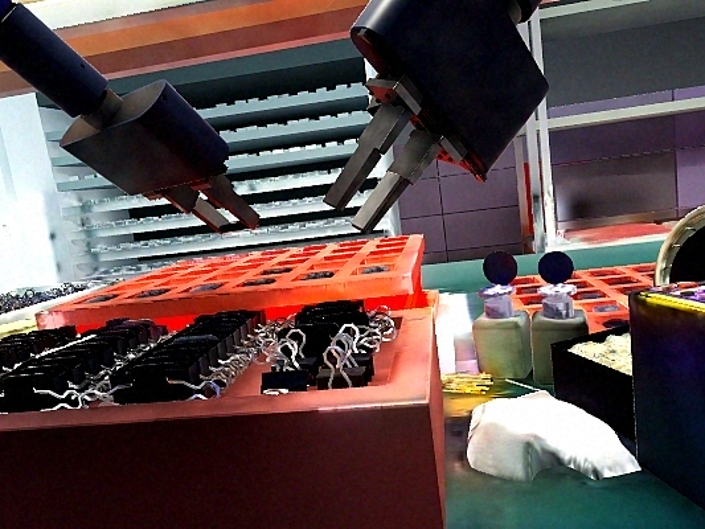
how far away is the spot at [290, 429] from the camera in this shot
332 mm

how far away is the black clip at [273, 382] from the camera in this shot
367 mm

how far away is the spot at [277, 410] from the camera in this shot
332 mm

